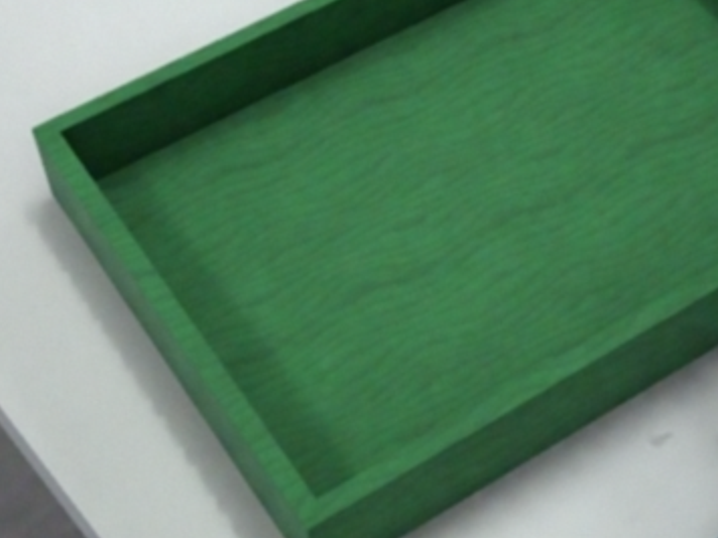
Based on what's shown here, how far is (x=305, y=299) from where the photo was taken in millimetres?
657

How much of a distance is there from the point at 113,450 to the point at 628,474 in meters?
0.18

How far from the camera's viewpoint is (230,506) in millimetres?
612

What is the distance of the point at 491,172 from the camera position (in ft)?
2.25

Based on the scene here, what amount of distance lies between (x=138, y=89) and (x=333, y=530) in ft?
0.66

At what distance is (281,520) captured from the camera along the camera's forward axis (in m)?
0.59

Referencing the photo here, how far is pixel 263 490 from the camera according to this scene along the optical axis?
596mm

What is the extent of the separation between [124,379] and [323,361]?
7.3cm

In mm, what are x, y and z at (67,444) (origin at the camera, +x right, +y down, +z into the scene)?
(-102, 61, 632)

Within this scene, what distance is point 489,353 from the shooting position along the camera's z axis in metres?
0.64

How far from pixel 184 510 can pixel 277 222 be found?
12.4cm

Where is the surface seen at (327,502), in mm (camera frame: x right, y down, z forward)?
(-10, 74, 565)

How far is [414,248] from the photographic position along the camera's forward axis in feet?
2.19

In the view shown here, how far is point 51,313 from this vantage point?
667mm

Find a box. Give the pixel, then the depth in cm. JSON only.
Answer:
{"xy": [593, 168], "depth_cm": 68.5}
